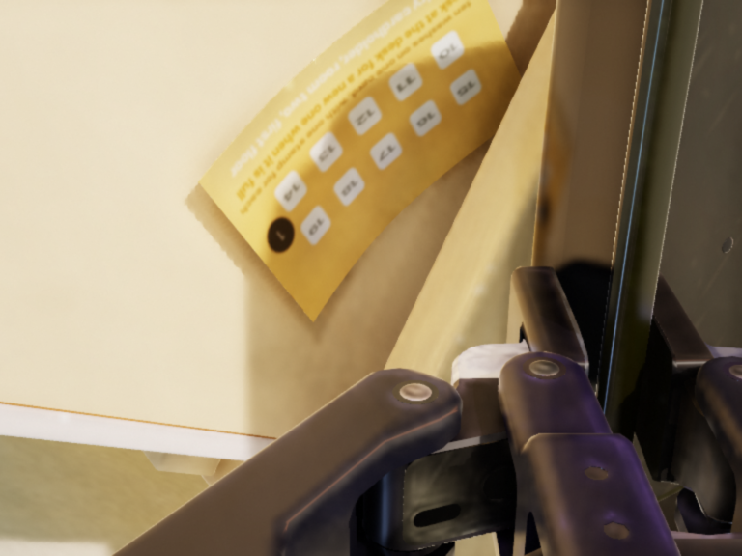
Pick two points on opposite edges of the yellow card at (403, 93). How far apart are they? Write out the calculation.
Real size ≈ 8.6 cm
Edge pixels: (254, 250), (489, 5)
Size in the image = √((489 - 254)² + (250 - 5)²) = 339 px
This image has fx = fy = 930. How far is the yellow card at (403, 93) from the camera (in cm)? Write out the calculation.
Distance from the camera = focal length · real size / size in the image = 930 · 8.6 / 339 = 23.6 cm
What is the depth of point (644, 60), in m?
0.12
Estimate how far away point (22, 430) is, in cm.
20.9
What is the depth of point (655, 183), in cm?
12.6
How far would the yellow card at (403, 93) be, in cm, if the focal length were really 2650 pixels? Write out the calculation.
Distance from the camera = focal length · real size / size in the image = 2650 · 8.6 / 339 = 67.2 cm
